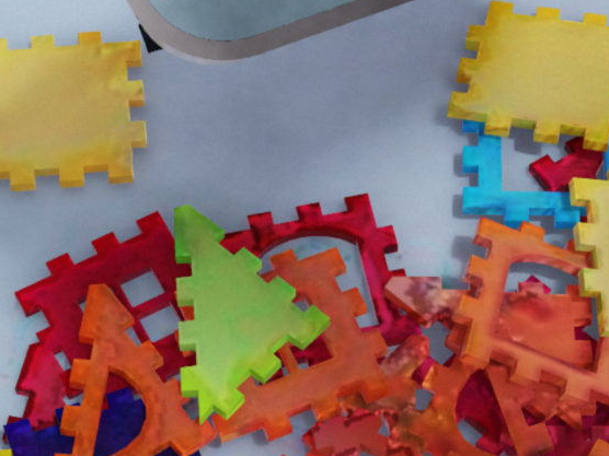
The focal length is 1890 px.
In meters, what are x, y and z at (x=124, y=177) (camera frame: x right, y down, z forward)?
(-0.051, -0.014, 0.539)

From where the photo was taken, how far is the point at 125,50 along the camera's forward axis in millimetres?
559

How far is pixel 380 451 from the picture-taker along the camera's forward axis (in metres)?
0.491

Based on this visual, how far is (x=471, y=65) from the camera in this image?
55.2cm

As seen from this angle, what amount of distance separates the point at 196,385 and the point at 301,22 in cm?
16.3

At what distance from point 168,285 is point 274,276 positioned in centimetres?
3.0

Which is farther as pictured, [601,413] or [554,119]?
[554,119]

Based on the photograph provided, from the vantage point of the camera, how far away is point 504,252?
0.512 meters

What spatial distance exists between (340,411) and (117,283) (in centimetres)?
7.3

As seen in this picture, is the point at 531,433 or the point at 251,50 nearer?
the point at 251,50

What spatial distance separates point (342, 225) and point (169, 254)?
0.161 feet

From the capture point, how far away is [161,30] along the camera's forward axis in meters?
0.355

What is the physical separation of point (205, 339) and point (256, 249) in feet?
0.118

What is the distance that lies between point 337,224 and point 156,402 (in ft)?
0.248

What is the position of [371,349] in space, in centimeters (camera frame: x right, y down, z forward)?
(1.8, 3.2, 50.5)

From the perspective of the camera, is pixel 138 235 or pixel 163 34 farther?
pixel 138 235

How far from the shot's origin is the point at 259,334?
50.4 cm

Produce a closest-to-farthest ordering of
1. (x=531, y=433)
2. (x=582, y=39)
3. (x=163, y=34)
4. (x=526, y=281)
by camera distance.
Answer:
(x=163, y=34) → (x=531, y=433) → (x=526, y=281) → (x=582, y=39)

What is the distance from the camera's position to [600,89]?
0.544 meters

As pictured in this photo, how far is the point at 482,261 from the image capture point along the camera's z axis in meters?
0.507

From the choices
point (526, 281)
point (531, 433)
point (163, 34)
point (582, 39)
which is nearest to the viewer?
point (163, 34)

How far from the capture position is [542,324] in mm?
510

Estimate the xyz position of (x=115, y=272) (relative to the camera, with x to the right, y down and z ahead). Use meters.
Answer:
(-0.052, 0.012, 0.523)
